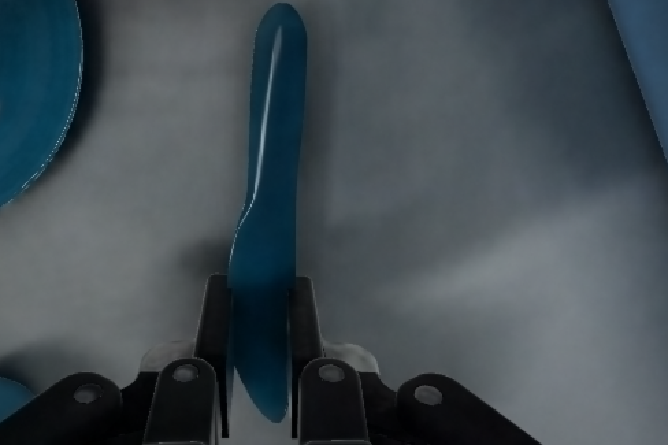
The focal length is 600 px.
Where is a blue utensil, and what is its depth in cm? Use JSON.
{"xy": [271, 219], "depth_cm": 14.9}
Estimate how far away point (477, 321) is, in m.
0.178
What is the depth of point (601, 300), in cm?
17.6
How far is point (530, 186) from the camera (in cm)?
17.0
